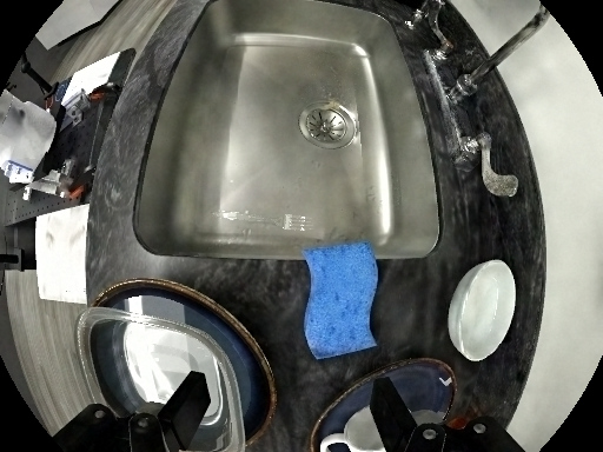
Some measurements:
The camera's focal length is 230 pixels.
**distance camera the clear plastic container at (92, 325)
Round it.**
Approximately 13 centimeters.

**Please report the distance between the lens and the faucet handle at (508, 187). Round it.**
17 centimeters from the camera.

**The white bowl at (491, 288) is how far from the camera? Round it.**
Estimated at 25 centimeters.

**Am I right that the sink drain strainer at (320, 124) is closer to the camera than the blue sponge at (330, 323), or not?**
Nope

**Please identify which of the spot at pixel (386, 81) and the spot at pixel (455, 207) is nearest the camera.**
The closer one is the spot at pixel (455, 207).

